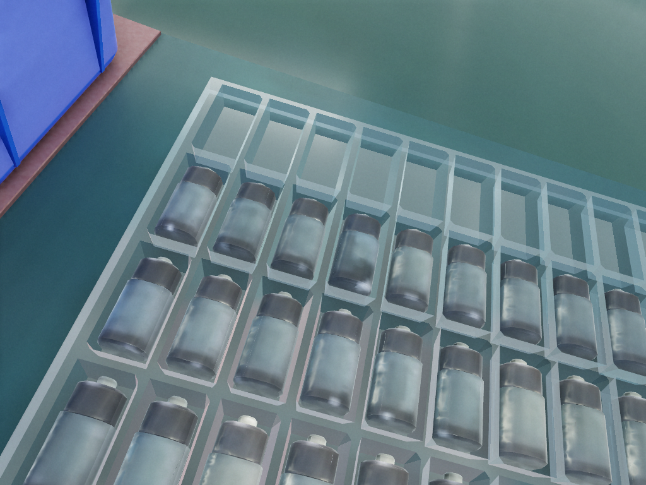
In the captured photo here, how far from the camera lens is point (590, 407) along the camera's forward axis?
128 mm

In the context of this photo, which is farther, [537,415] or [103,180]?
[103,180]

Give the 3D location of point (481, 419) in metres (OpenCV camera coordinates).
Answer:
(0.039, 0.043, 0.122)

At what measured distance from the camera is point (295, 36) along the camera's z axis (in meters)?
0.21

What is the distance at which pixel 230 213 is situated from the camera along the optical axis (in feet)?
0.46

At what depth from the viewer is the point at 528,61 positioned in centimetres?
23.4

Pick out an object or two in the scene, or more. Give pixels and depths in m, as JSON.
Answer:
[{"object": "translucent grey cylinder", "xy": [262, 369], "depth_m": 0.117}]

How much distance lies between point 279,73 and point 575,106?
0.433 feet

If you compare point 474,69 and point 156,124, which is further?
point 474,69

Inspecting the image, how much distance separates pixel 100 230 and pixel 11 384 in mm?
46

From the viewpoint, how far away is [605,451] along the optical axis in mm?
122

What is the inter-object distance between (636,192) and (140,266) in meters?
0.18

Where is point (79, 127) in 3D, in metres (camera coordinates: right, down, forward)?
(-0.078, -0.037, 0.160)

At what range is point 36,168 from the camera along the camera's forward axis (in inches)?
5.79

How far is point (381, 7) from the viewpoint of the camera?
9.28 inches

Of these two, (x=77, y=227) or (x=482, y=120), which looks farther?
(x=482, y=120)

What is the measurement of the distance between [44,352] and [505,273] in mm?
126

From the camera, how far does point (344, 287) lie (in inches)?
5.43
